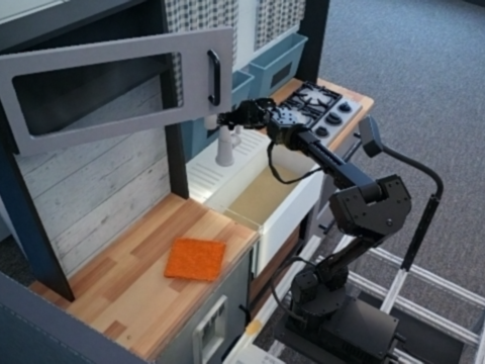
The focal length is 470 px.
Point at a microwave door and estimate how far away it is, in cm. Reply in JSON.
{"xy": [153, 87], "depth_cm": 70.1}
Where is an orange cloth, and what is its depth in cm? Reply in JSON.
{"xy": [204, 257], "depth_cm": 98.2}
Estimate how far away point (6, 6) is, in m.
1.314
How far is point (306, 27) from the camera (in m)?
1.458
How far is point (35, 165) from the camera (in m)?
0.732
